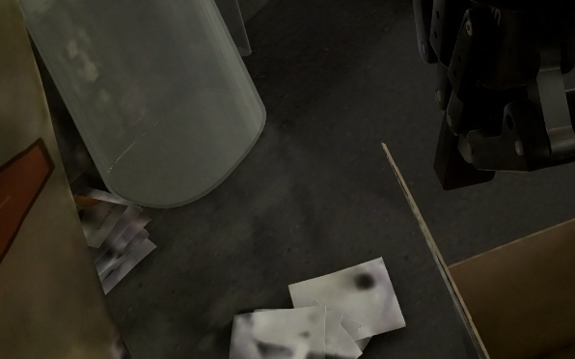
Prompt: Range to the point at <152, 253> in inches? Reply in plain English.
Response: The point at <152, 253> sits about 36.8 in away.

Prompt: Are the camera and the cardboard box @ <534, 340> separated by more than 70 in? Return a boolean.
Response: False

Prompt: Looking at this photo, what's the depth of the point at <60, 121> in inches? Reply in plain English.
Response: Its depth is about 38.5 in.

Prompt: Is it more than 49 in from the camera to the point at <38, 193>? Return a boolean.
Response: False

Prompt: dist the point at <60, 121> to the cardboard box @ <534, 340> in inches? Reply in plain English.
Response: Around 13.3 in, point to point.

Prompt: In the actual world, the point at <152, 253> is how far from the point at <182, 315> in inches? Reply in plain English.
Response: Close to 2.2 in.

